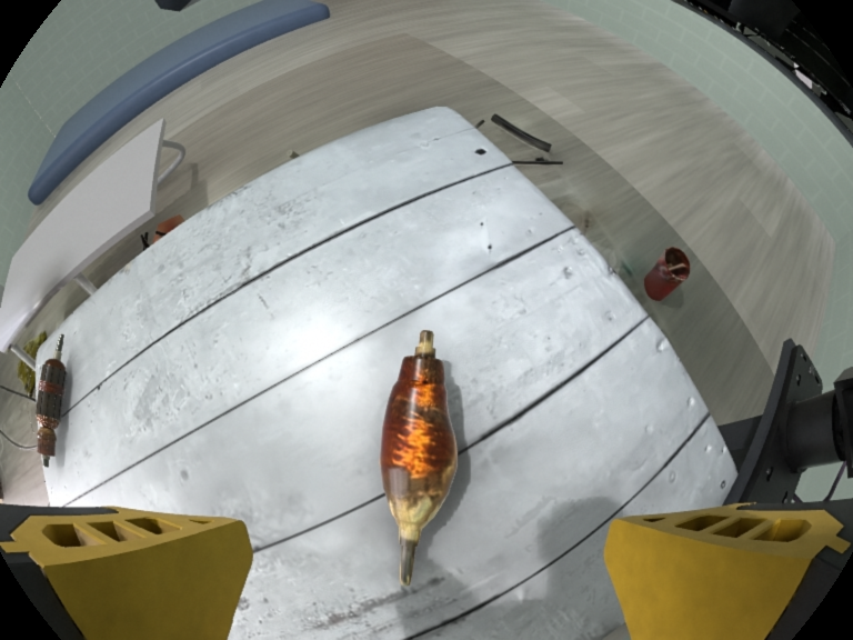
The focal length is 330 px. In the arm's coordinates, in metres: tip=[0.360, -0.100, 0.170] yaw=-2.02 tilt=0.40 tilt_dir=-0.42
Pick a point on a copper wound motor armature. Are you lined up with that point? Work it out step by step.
Copper wound motor armature: at (57, 382)
Going straight down, the gripper lands at: (429, 503)
Offset right in the picture: about -0.379 m
Offset up in the picture: about 0.037 m
Picture right, in the arm's axes = (cos(yaw), sin(yaw)) = (cos(-2.02), sin(-2.02)) = (-0.434, -0.901)
Picture up, in the arm's axes = (-sin(yaw), cos(yaw)) = (0.901, -0.434)
Move = offset right * picture right + offset up * picture up = -0.379 * (-0.434, -0.901) + 0.037 * (0.901, -0.434) = (0.198, 0.325) m
Target = tip + move = (0.360, -0.100) + (0.198, 0.325) = (0.558, 0.225) m
Distance to move = sqrt(0.198^2 + 0.325^2) = 0.381 m
Lined up (within 0.02 m)? 0.381 >= 0.02, so no
